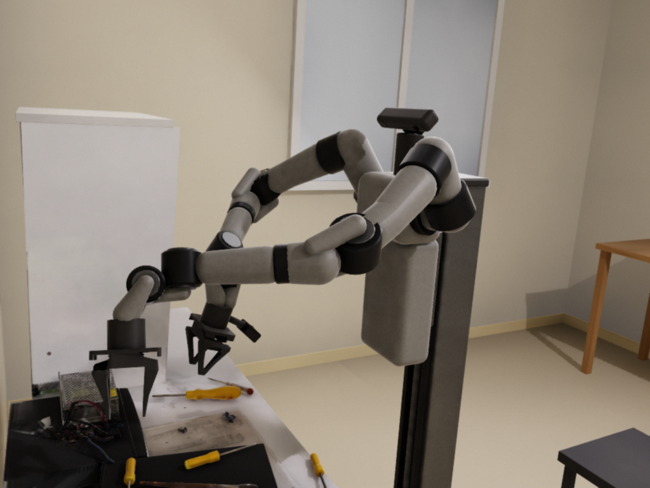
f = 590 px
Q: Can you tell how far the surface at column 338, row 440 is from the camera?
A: 248.4 cm
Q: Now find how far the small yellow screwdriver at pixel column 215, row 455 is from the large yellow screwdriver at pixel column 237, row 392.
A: 30.5 cm
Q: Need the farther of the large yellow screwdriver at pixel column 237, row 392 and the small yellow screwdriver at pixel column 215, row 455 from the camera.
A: The large yellow screwdriver
